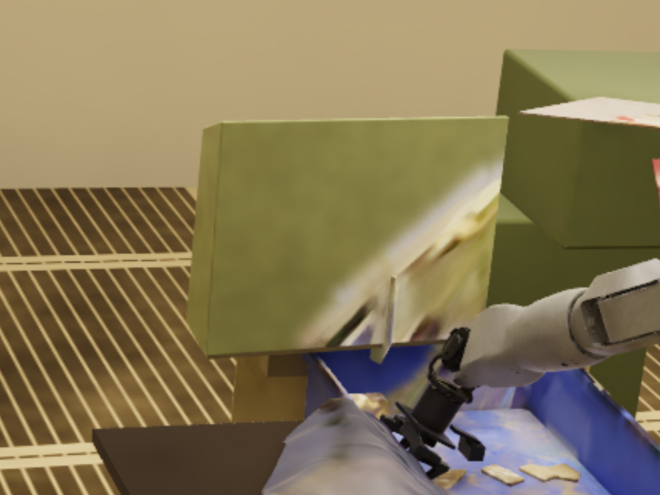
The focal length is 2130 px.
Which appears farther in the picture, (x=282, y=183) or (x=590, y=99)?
(x=590, y=99)

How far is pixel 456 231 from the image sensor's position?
10.469 feet

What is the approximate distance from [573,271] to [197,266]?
880 millimetres

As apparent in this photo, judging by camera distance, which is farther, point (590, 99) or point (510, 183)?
point (510, 183)

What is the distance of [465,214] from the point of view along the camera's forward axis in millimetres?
3188

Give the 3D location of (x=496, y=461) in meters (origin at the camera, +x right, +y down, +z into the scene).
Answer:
(0.251, 0.325, 3.210)

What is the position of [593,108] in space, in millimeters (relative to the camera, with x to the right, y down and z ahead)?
(424, -225, 3432)

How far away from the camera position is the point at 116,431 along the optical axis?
2891mm

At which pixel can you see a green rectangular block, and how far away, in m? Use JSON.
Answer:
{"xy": [316, 189], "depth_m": 3.078}

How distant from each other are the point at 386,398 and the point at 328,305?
25.4 cm

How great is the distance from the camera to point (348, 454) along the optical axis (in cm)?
282.0

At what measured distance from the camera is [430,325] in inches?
127.03

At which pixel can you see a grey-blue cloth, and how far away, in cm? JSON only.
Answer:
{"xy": [322, 454], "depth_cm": 282.2}

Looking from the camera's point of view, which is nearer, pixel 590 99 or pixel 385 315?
pixel 385 315

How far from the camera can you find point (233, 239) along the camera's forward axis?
3.053m

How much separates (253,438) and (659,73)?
1.201 metres

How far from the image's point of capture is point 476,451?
3.112 metres

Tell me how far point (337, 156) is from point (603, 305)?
21.81 inches

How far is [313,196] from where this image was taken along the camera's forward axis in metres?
3.080
